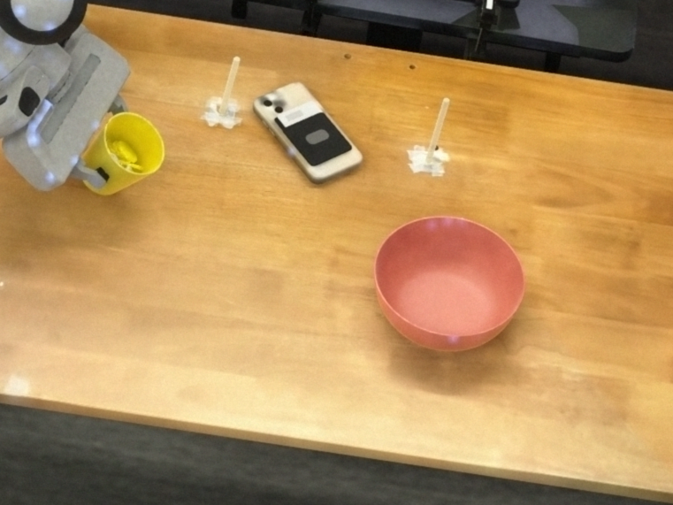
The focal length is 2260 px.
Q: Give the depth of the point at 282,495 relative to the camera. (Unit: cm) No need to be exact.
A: About 327cm from the camera.
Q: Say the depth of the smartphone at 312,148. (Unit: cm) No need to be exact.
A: The depth is 267cm.
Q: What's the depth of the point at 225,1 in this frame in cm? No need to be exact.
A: Depth: 388cm.
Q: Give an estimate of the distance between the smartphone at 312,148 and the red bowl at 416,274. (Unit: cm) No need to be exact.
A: ~21cm
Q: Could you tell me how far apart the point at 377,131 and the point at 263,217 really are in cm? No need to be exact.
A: Roughly 20cm in a straight line.
